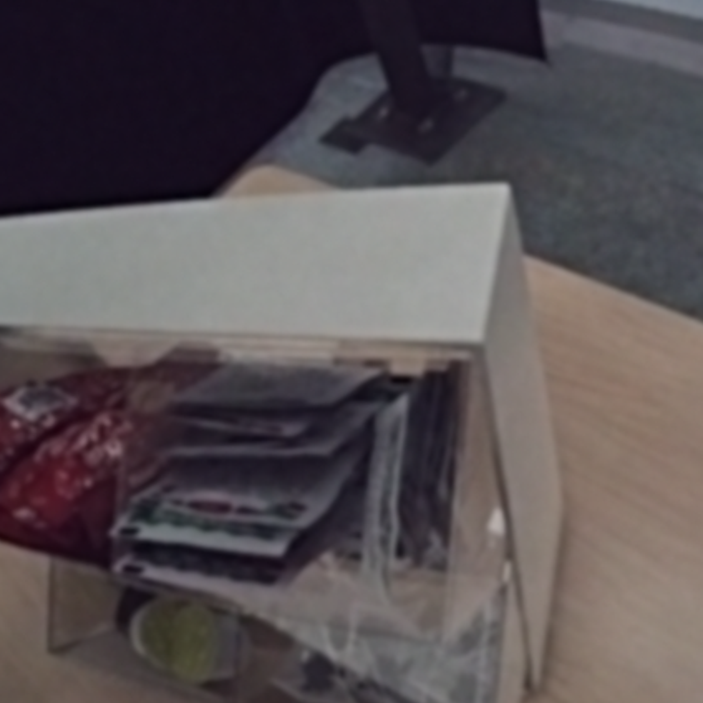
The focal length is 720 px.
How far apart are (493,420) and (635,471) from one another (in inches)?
9.42

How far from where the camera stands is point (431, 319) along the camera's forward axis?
0.212 meters

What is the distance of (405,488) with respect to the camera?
9.87 inches

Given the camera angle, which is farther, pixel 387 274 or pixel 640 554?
pixel 640 554

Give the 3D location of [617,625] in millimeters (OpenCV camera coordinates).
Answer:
(146, 156, 367)

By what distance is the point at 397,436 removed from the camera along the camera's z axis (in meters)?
0.237

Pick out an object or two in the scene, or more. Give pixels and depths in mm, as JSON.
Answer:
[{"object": "white herb sachet", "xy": [287, 518], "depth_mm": 239}, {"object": "red sachet", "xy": [17, 425], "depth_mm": 299}]

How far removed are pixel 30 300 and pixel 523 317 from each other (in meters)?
0.199

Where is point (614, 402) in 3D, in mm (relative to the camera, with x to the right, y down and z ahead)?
(169, 34, 447)

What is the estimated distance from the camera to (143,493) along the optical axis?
26.5 centimetres

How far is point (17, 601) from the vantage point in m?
0.499

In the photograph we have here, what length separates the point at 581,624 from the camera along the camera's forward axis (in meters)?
0.375

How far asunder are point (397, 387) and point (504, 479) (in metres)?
0.076

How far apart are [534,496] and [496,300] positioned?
0.402 ft

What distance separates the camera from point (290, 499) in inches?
9.95

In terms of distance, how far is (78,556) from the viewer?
26.0 cm

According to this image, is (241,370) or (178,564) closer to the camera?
(178,564)

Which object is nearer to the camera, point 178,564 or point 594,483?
point 178,564
